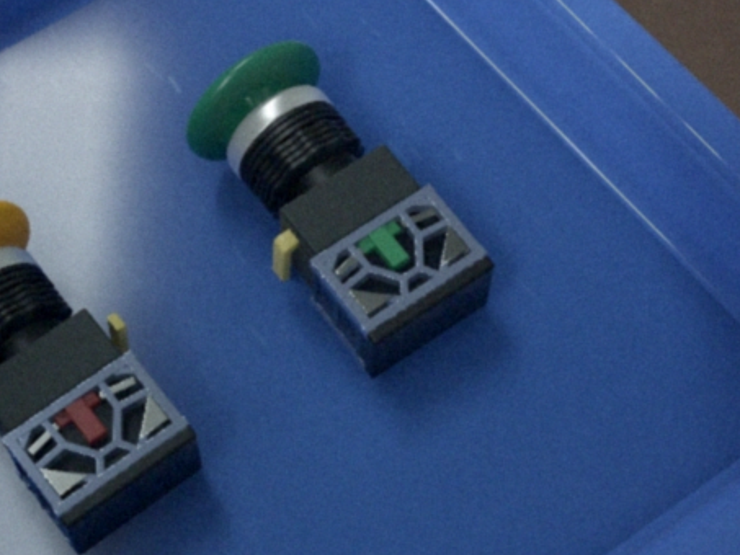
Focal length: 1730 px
- How far would I have to move to get from the green push button at (293, 157) to the yellow push button at (31, 381) in a straight line?
- about 0.081m
- How far would I have to move to get from the point at (360, 38) to the point at (8, 93) in a straight line?
- about 0.096m
- How far would I have to move to get from the point at (214, 124) to the point at (167, 454) in a straight line?
- about 0.087m
- How far would I have to move to get from the point at (121, 172) to the point at (218, 324) in a straight line?
- about 0.053m
- Relative to the camera, is the point at (121, 172) farther off than the yellow push button at (31, 381)?
- yes
